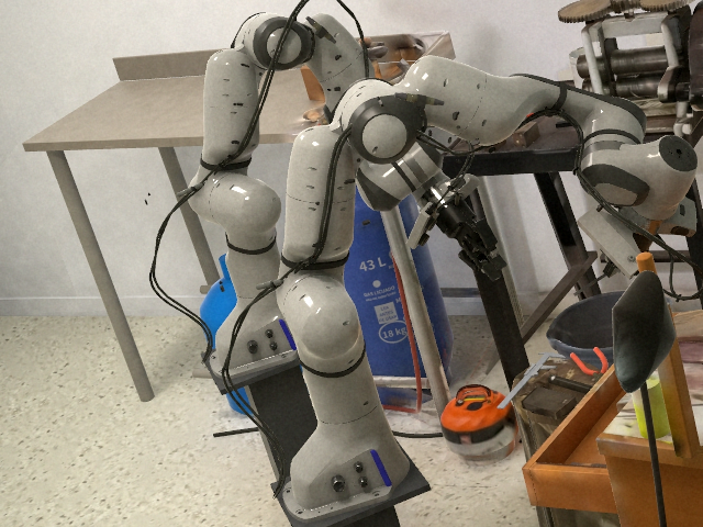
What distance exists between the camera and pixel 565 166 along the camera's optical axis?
337.9 cm

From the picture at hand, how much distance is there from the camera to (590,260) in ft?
13.48

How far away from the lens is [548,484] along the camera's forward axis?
7.847 ft

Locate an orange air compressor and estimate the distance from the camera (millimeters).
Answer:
[497,432], 3756 millimeters

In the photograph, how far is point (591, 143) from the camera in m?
2.44

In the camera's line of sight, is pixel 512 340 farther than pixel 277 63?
Yes

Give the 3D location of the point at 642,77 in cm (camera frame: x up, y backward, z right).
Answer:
(40.9, -332.8, 63.8)

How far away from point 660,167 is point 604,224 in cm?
16.7

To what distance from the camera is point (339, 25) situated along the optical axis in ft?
9.83

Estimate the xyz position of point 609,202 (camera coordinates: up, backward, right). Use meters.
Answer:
(0.098, -2.440, 0.415)

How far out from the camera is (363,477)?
8.297ft

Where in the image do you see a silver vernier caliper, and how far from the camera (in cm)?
(533, 372), 334.4 cm

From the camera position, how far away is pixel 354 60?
9.830ft

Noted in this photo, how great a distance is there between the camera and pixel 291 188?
7.809 feet

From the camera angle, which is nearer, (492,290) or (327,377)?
(327,377)

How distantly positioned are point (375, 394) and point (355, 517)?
206mm

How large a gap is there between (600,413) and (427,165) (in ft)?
2.41

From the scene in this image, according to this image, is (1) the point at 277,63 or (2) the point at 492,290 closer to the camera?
(1) the point at 277,63

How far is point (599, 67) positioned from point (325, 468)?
4.093 ft
